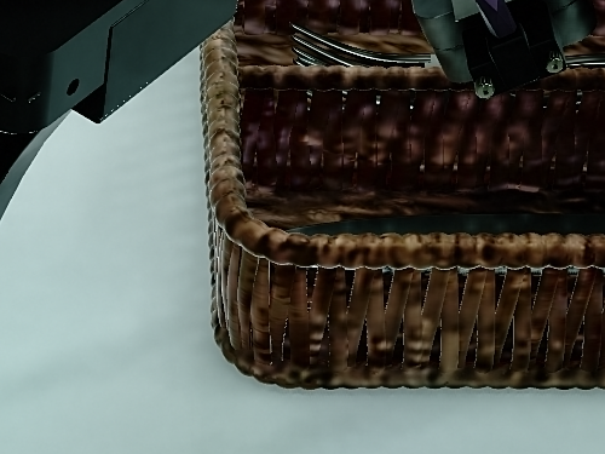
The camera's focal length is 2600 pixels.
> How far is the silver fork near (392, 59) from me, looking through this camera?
About 78.6 centimeters.
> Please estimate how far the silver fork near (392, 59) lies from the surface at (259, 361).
About 14.3 centimeters.
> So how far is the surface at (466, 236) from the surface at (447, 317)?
About 2.5 centimeters.
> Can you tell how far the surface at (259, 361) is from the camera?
About 67.8 centimeters.
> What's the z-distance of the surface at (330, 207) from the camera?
About 73.4 centimeters.
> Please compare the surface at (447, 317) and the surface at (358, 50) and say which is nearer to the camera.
The surface at (447, 317).
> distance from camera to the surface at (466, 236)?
About 65.3 centimeters.
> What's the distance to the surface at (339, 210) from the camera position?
About 73.4 centimeters.
